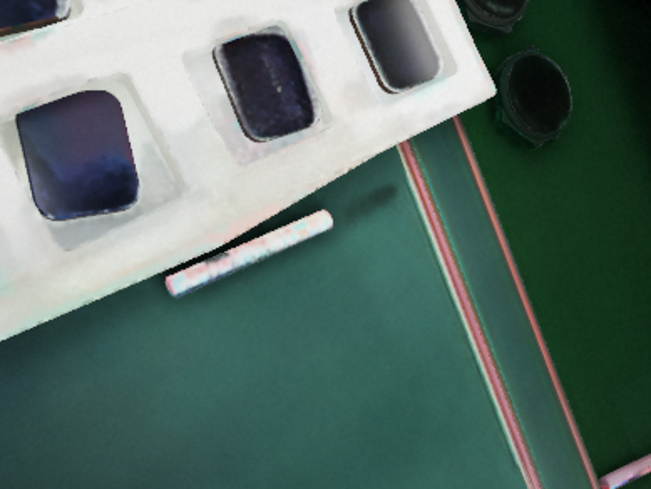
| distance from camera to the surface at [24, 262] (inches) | 9.5 |
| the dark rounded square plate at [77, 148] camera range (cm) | 25.9 |
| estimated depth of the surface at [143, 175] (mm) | 273 |
